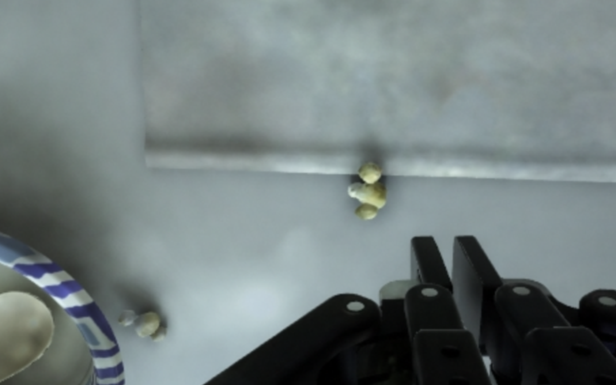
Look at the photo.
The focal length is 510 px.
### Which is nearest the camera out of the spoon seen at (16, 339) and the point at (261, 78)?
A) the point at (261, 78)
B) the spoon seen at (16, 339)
A

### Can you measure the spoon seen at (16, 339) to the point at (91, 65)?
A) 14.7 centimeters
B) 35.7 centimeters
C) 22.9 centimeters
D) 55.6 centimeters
A

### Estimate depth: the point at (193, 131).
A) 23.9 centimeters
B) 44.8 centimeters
A

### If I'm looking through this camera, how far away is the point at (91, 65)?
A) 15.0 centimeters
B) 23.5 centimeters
B

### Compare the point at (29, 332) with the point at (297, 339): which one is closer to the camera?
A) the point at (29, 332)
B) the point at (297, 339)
B

